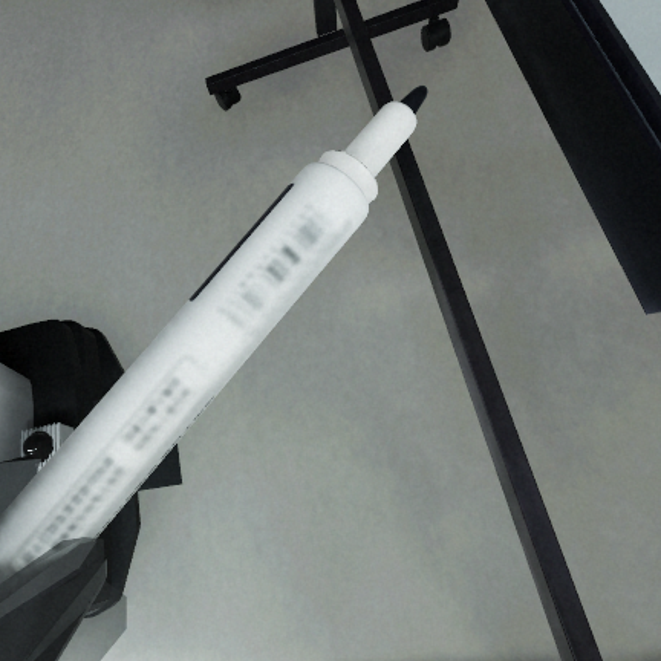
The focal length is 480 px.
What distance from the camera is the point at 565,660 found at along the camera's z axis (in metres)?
0.492

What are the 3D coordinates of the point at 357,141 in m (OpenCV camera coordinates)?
(0.001, -0.034, 0.092)

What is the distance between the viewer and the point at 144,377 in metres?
0.073

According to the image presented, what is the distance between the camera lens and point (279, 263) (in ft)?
0.266

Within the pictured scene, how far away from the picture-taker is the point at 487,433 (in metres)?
0.559

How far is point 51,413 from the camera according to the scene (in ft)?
2.382

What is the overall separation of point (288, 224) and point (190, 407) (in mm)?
35

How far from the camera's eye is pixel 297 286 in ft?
0.277

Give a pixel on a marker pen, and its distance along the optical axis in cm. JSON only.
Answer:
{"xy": [69, 510], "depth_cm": 6.7}

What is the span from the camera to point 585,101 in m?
0.247

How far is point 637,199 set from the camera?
229mm

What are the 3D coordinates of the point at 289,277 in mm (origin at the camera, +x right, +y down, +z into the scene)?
(-10, -9, 82)
